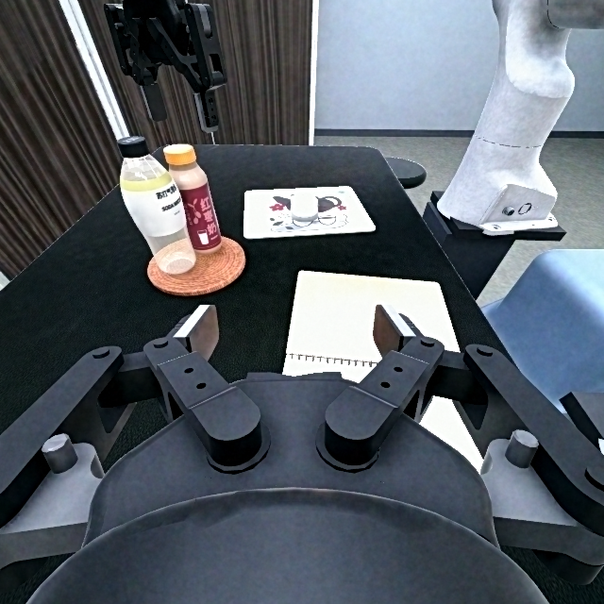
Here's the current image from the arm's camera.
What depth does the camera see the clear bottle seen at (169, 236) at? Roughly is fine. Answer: Approximately 38 centimetres.
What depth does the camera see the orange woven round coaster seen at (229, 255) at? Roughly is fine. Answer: Approximately 47 centimetres.
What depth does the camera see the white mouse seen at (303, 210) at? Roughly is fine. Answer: Approximately 55 centimetres.
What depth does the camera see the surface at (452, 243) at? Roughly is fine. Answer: Approximately 57 centimetres.
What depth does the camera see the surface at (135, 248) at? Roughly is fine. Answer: Approximately 50 centimetres.
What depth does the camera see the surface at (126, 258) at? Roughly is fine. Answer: Approximately 48 centimetres.
